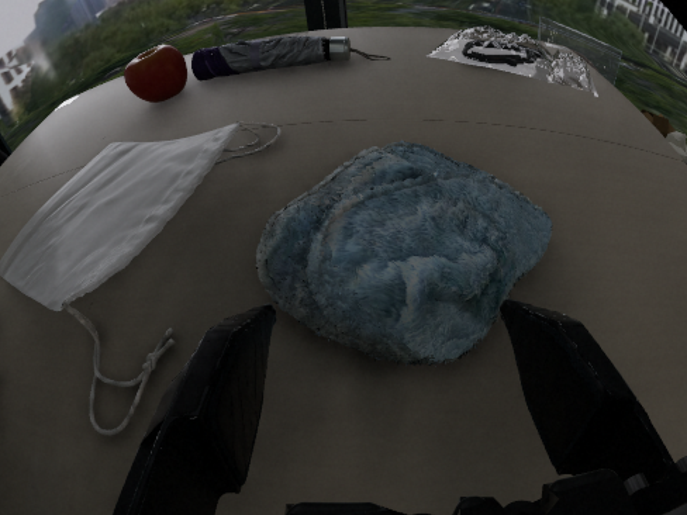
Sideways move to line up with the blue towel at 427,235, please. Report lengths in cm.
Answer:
2.6 cm right
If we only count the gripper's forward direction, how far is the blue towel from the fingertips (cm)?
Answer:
7.6 cm
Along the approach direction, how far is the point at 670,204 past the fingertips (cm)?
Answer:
15.9 cm
